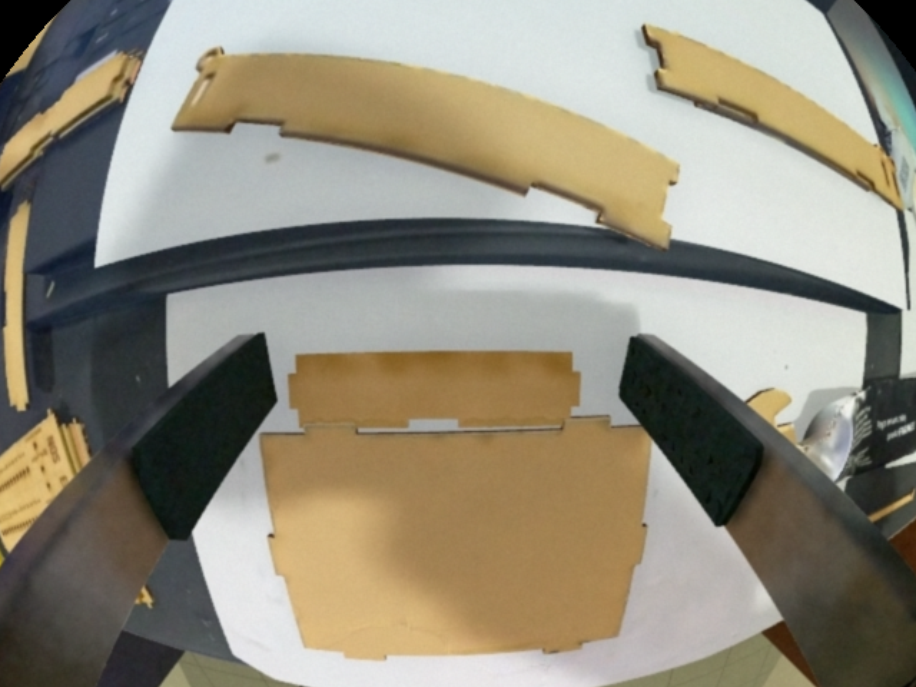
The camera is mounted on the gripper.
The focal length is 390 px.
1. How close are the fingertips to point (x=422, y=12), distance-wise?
Looks like 0.10m.
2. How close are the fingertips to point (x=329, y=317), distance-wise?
Looks like 0.04m.
